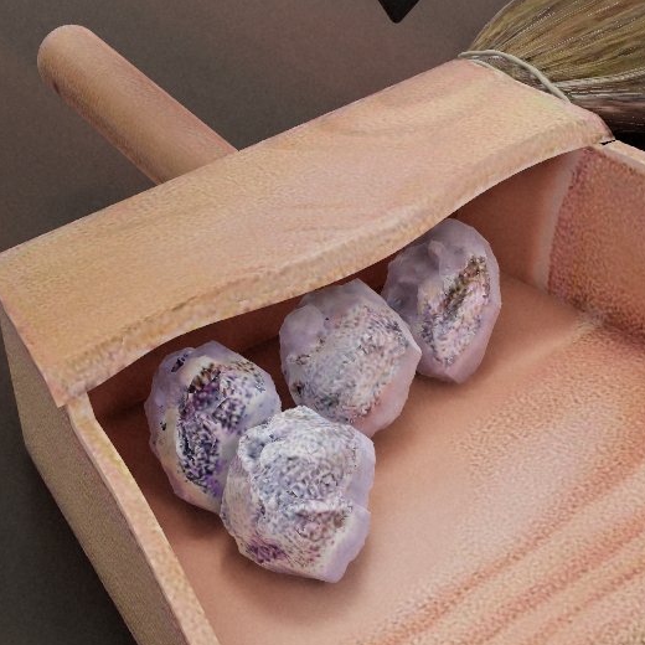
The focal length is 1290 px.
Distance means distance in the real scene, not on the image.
What distance is there between the spot at (360, 620) and the spot at (473, 412)?
about 3.1 in
Find the real distance, not the image one, between the spot at (473, 557) and the spot at (365, 14).
about 12.5 in
Estimate the true distance between the spot at (524, 401) and the spot at (571, 514).
about 1.8 in
camera to the spot at (473, 412) distance pls
about 14.1 in
The spot at (44, 223) or the spot at (524, 401), which one's closer?
the spot at (524, 401)
The spot at (473, 557) and the spot at (365, 14): which one is nearer to the camera?
the spot at (473, 557)
What's the range from the camera to the spot at (571, 514)?
about 12.8 in
What's the depth of the spot at (360, 620) in this frame?
about 11.8 in
